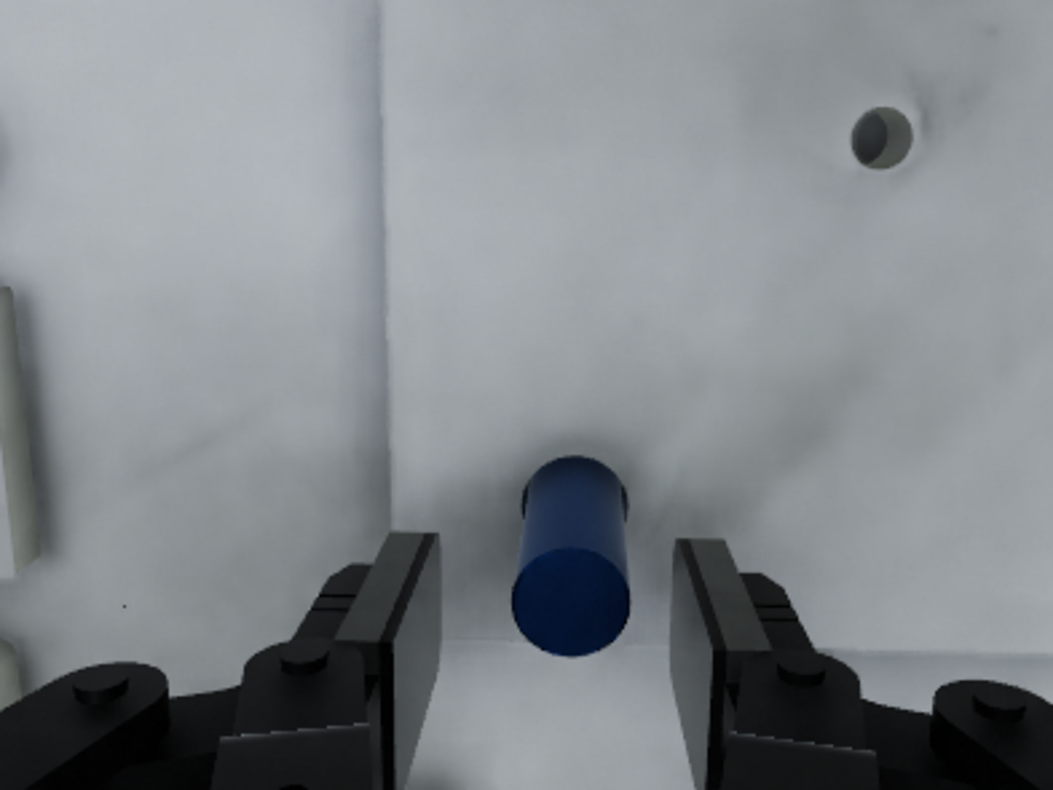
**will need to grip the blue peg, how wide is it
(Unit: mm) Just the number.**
15

